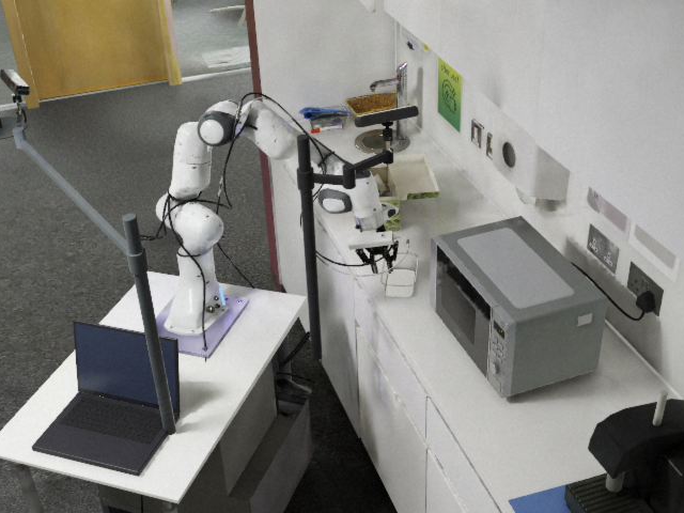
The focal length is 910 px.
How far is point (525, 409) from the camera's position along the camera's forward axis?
7.562 ft

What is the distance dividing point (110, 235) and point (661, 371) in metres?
1.46

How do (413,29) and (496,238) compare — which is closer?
(496,238)

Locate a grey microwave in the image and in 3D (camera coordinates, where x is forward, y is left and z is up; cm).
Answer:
[493,271], at (237.0, -39.4, -4.0)

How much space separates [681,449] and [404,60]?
2212 mm

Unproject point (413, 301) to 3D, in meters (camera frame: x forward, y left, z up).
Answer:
(2.705, -0.212, -0.135)

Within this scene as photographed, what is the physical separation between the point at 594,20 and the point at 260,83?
202.8 cm

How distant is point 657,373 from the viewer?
2.39 m

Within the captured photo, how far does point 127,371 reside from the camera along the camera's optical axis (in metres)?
2.54

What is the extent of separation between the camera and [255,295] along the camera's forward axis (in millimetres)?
3016

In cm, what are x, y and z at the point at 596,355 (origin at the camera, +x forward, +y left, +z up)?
(235.6, -66.1, -25.6)

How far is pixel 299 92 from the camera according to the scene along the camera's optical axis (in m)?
3.71

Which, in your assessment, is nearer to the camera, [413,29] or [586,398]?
[586,398]

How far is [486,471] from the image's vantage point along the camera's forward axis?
2137 mm

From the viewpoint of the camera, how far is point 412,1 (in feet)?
8.94

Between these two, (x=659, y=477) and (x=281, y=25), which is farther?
(x=281, y=25)

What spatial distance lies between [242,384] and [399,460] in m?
0.58

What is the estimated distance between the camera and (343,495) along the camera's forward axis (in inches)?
128.32

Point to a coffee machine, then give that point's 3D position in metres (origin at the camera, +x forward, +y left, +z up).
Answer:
(637, 437), at (1.863, -0.605, -0.371)

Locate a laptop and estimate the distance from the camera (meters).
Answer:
[121,418], 2.522 meters
